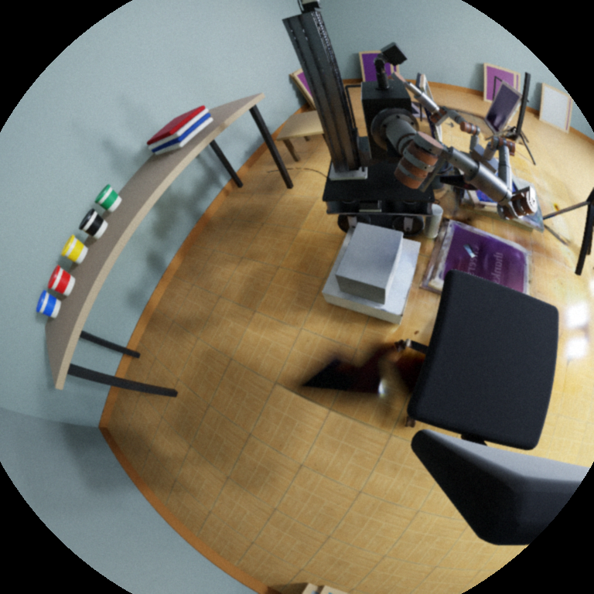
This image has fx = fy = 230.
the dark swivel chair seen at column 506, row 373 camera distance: 0.422 meters
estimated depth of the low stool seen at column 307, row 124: 1.579 meters
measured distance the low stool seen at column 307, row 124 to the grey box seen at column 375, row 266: 1.484 meters
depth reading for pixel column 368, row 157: 0.899 meters
